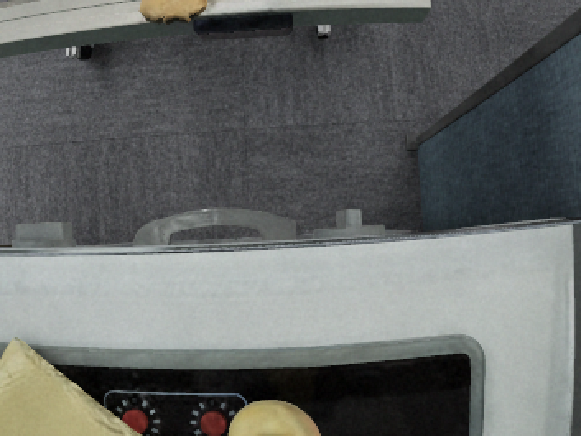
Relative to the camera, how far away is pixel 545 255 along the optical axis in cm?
21.8

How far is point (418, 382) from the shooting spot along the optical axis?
215 millimetres

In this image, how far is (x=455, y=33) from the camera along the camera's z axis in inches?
33.81

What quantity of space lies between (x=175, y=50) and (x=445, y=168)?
1.698 ft

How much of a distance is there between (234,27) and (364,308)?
0.457 feet

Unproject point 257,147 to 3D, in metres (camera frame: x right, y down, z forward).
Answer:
(-0.056, -0.121, 0.864)

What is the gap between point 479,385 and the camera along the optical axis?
214mm

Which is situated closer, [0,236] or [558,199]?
[558,199]

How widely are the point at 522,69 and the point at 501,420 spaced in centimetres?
31.4

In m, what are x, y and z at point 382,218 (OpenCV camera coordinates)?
(0.156, 0.001, 0.858)

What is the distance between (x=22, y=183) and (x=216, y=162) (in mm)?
382

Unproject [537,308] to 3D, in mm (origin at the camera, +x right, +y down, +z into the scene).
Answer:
(115, 44, 218)

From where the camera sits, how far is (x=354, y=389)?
215 millimetres

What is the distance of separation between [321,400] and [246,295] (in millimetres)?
57

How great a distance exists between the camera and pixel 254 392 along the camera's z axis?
0.709ft

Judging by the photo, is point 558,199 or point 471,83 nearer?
point 558,199

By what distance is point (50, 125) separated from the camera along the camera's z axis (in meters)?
0.872

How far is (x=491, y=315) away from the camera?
21.8 cm

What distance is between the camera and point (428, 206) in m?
0.803

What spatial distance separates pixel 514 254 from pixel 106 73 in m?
0.838
